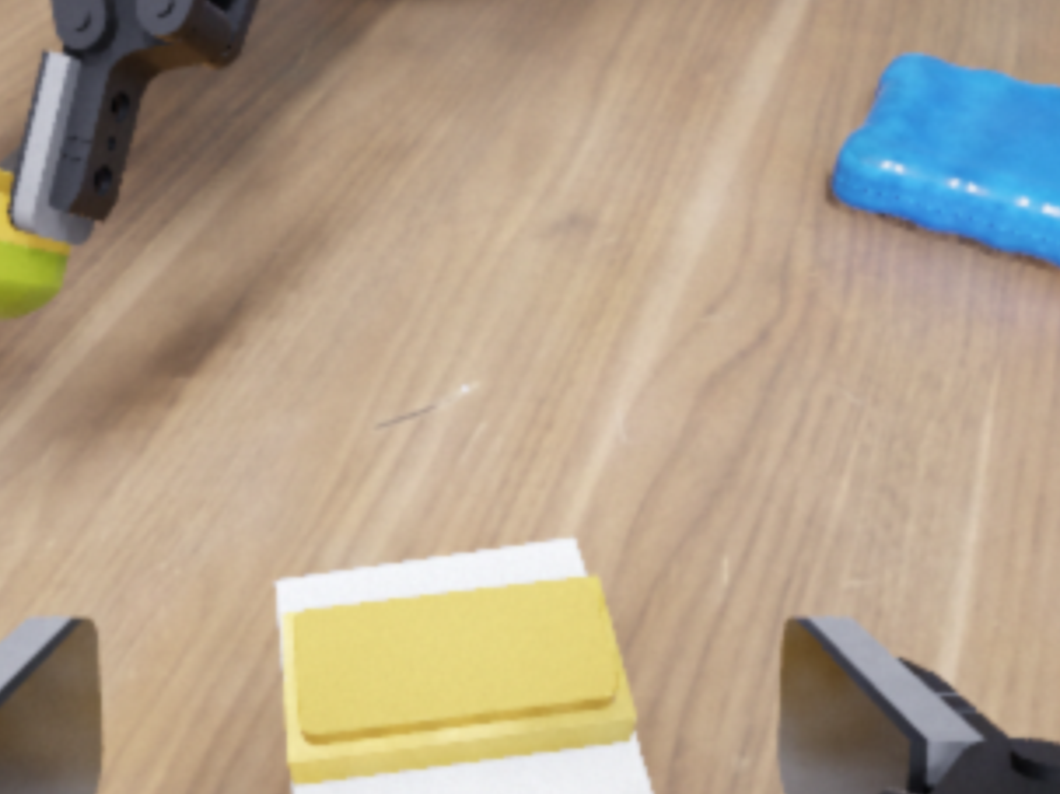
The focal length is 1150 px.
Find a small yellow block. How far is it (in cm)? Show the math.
Pixel: (533, 676)
Endpoints: (283, 699), (618, 655)
Span in the image = √((618 − 283)² + (699 − 655)²) = 338 px
Actual span ≈ 6.3 cm
Depth = focal length × actual span / span in the image = 1150 × 6.3 / 338 = 21.4 cm
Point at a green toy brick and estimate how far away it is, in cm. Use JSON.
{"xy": [33, 274], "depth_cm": 25.5}
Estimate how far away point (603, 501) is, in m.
0.342
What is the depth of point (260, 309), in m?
0.401
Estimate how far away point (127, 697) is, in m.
0.299
